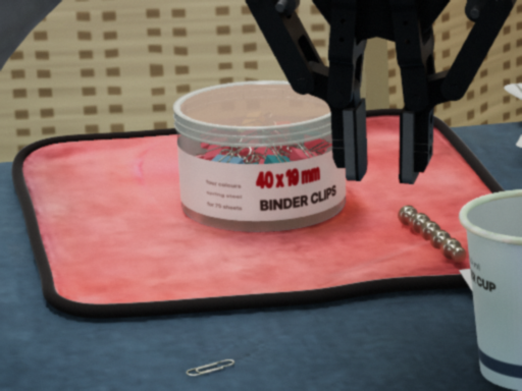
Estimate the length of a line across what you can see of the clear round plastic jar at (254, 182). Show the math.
Physical size ≈ 10.2 cm
Edge pixels: (179, 181), (345, 184)
Size in the image = √((345 − 179)² + (184 − 181)²) = 166 px
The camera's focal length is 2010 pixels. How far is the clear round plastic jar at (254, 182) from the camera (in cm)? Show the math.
Distance = focal length × physical size ÷ size in the image = 2010 × 10.2 ÷ 166 = 123.5 cm
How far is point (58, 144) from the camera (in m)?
1.38
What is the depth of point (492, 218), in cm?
102.1
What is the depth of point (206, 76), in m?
1.97
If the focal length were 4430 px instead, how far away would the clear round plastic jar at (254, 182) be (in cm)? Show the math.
Distance = focal length × physical size ÷ size in the image = 4430 × 10.2 ÷ 166 = 272.2 cm
